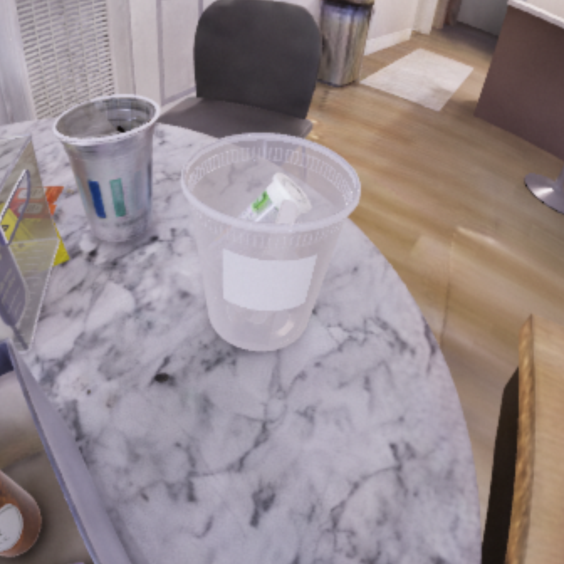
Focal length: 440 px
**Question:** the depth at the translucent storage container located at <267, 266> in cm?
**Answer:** 27.0 centimeters

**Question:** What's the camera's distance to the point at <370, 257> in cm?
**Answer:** 44.5 centimeters

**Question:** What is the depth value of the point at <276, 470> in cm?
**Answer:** 28.1 centimeters

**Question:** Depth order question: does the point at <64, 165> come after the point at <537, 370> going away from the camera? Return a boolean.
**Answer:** true

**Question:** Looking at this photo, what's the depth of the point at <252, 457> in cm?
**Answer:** 28.6 centimeters

